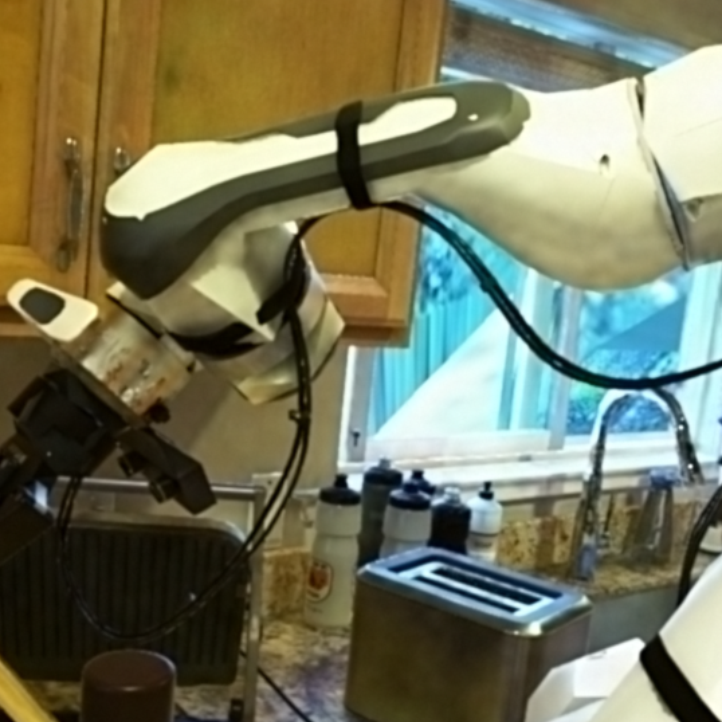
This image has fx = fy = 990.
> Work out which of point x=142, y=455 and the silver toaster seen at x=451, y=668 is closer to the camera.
point x=142, y=455
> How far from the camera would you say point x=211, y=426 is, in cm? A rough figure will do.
147
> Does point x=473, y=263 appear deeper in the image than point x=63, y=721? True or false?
False.
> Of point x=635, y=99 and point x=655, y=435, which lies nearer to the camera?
point x=635, y=99
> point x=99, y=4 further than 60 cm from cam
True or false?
True.
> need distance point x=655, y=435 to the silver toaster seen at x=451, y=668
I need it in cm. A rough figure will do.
137
